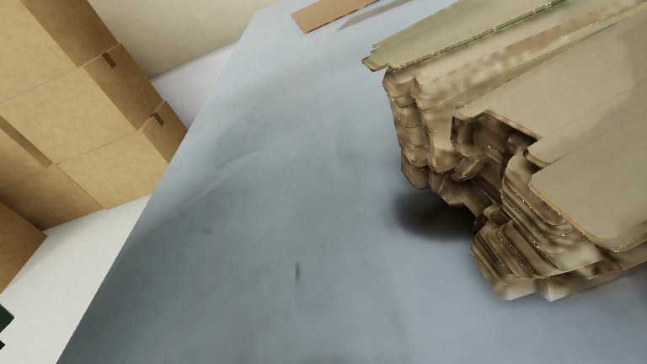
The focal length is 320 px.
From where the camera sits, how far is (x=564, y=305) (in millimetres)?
139

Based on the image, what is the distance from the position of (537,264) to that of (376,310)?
80 mm

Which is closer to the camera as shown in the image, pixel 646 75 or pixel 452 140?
pixel 646 75

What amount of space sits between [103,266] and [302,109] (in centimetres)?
176.3

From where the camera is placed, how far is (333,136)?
0.318 meters

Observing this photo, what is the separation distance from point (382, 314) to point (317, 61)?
0.441 meters

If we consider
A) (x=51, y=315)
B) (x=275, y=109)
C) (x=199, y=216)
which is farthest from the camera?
(x=51, y=315)

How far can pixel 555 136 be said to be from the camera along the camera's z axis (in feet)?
0.340

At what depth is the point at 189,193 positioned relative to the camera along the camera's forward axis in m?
0.336

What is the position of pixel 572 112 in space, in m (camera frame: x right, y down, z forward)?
(0.085, -0.024, 0.108)

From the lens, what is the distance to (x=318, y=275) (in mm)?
198

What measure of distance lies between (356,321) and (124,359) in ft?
0.509

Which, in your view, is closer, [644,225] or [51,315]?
[644,225]

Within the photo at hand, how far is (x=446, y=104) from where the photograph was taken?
0.532 feet

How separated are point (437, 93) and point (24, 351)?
1.974m

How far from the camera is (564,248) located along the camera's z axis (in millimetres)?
113

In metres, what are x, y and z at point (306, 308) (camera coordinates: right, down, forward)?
(-0.010, 0.074, 0.183)

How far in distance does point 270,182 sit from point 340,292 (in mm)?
143

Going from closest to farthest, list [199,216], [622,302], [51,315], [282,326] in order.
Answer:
[622,302], [282,326], [199,216], [51,315]

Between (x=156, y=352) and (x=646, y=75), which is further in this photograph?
(x=156, y=352)

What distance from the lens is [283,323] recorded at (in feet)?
0.594

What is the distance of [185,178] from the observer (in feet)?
1.203

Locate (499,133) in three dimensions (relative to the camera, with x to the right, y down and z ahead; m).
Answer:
(0.077, -0.021, 0.138)
